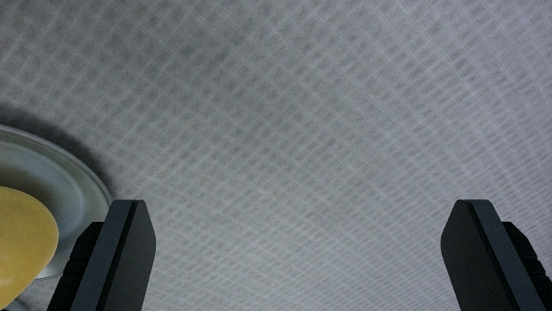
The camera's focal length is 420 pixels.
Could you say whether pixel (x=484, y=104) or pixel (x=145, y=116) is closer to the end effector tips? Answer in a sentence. Pixel (x=145, y=116) is nearer.
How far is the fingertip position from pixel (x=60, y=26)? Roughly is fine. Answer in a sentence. Distance is 16 centimeters.
